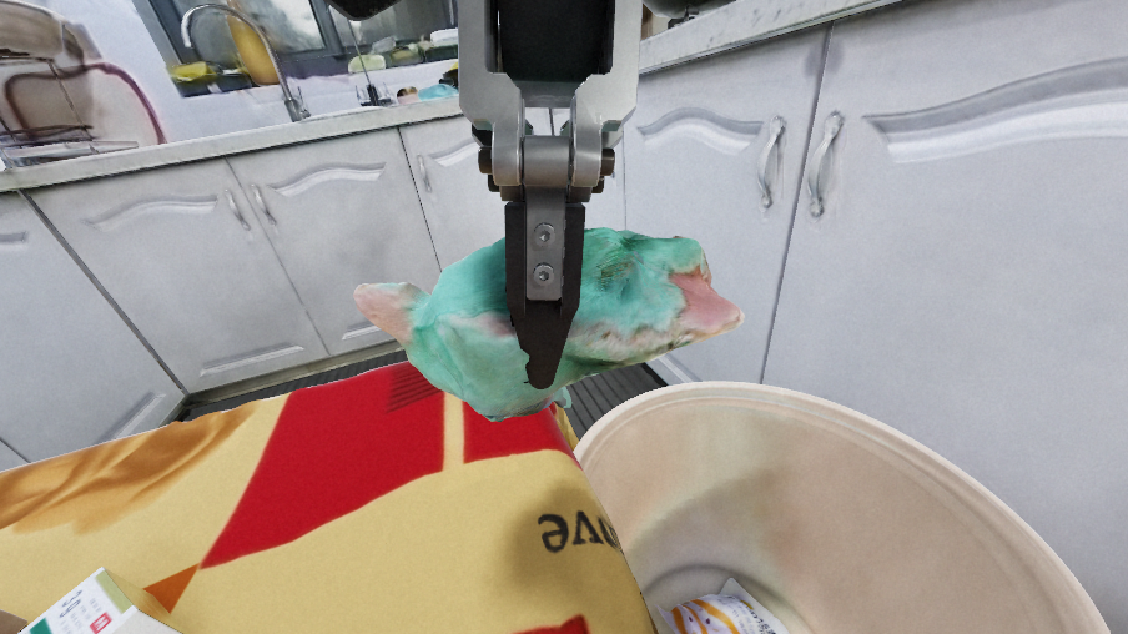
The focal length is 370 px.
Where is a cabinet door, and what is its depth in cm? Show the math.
Pixel: (209, 238)
Edges: (117, 304), (263, 227)
Span in pixels = sqrt((263 - 117)**2 + (304 - 227)**2) = 165 px
Actual span ~ 48.1 cm
Depth = focal length * actual span / span in pixels = 370 * 48.1 / 165 = 107.9 cm
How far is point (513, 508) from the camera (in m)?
0.194
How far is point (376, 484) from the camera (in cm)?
22.2
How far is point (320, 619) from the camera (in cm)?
16.2
